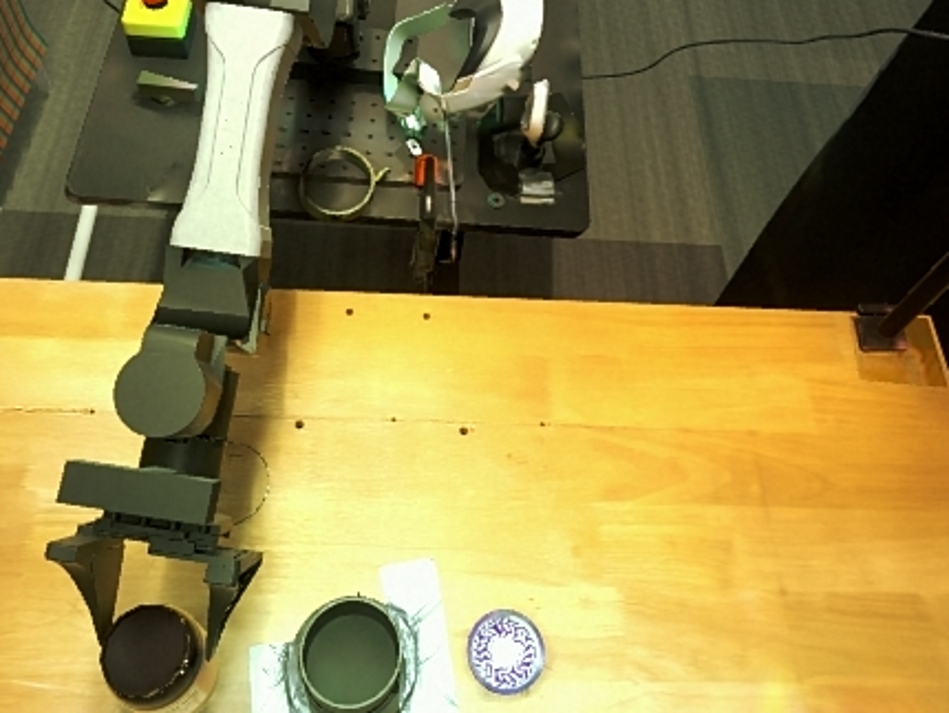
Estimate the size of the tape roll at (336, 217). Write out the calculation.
True span ≈ 8.9 cm
Edges: (320, 220), (355, 151)
Apparent span = √((355 - 320)² + (220 - 151)²) = 77 px
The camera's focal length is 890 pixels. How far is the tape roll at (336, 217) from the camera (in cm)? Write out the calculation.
Depth = focal length · true span / apparent span = 890 · 8.9 / 77 = 102.9 cm
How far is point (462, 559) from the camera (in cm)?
79.7
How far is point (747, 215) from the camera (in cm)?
213.9
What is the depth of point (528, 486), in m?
0.839
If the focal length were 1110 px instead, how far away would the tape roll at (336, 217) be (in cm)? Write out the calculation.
Depth = focal length · true span / apparent span = 1110 · 8.9 / 77 = 128.3 cm
